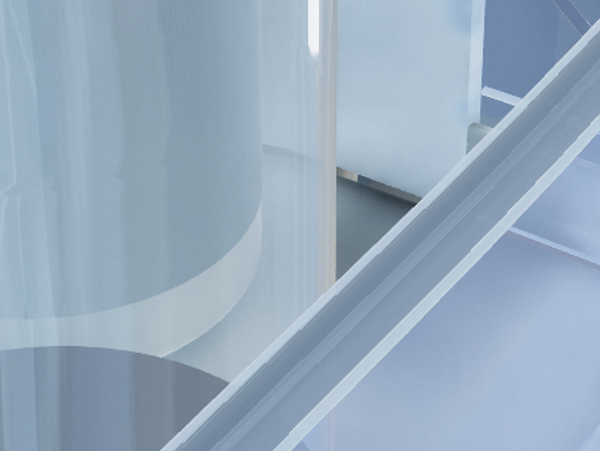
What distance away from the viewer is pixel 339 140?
1.539 ft

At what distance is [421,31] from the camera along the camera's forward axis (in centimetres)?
44.5

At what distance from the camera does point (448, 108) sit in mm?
450

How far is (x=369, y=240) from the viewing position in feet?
1.505

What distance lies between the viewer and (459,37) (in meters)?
0.440

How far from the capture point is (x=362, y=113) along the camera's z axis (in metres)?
0.463

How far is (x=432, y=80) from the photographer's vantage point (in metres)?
0.449

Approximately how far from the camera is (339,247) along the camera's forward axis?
1.500 feet

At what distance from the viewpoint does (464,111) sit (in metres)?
0.448
